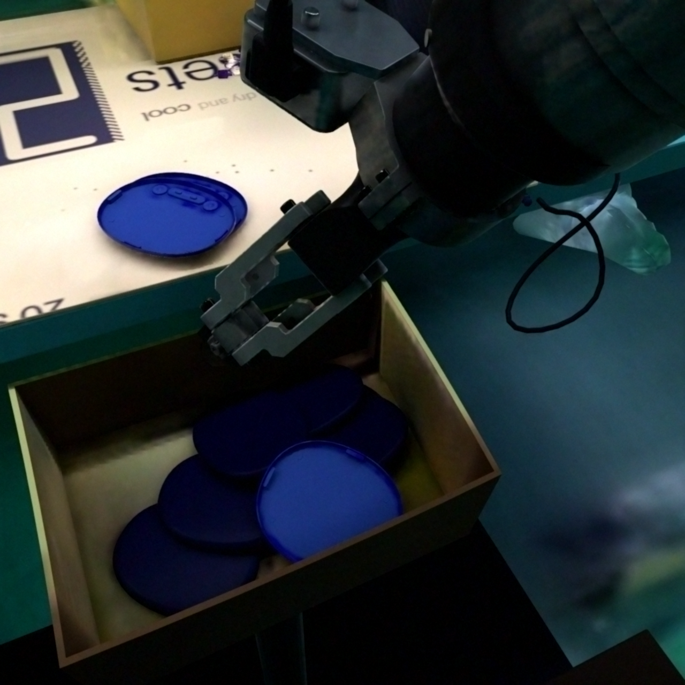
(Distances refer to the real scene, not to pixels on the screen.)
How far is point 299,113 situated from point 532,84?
8.8 cm

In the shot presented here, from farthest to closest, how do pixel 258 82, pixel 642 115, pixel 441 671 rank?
pixel 441 671
pixel 258 82
pixel 642 115

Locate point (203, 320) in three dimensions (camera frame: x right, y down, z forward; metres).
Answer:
(-0.049, -0.008, 0.251)

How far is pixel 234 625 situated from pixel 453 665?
719mm

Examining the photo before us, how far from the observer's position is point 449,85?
0.180m

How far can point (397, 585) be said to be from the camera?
1.043 meters

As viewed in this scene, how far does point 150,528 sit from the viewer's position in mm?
405

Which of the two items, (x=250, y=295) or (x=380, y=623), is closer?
(x=250, y=295)

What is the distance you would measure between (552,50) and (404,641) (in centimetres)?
95.3

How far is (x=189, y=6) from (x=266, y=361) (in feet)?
0.921

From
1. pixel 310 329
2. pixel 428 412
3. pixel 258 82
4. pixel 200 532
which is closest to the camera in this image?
pixel 258 82

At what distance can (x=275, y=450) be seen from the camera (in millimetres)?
416

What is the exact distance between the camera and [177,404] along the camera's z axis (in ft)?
1.521

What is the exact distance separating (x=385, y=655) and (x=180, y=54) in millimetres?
792

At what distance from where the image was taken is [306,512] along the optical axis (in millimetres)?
402

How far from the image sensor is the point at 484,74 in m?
0.174

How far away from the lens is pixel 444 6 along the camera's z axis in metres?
0.180

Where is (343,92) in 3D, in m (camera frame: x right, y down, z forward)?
(0.000, -0.079, 0.227)

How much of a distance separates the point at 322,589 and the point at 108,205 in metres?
0.250

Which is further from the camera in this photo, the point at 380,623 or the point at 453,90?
the point at 380,623

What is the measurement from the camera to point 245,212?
0.426 m

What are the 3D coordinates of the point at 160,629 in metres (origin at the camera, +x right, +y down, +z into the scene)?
(-0.077, 0.121, 0.305)

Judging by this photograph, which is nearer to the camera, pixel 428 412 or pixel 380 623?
pixel 428 412
